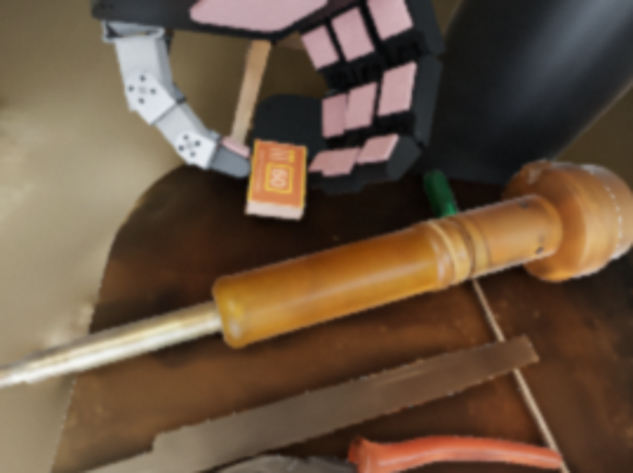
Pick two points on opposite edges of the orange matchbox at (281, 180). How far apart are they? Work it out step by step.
Real span ≈ 4.1 cm
Edges: (249, 176), (305, 183)
Span in the image = sqrt((305 - 249)^2 + (183 - 176)^2) = 56 px
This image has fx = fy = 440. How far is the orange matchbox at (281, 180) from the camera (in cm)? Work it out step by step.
Depth = focal length * real span / span in the image = 440 * 4.1 / 56 = 32.2 cm
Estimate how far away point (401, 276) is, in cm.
27.6
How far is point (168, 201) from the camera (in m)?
0.336
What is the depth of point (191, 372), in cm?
27.3
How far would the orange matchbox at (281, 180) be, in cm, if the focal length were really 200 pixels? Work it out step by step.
Depth = focal length * real span / span in the image = 200 * 4.1 / 56 = 14.6 cm
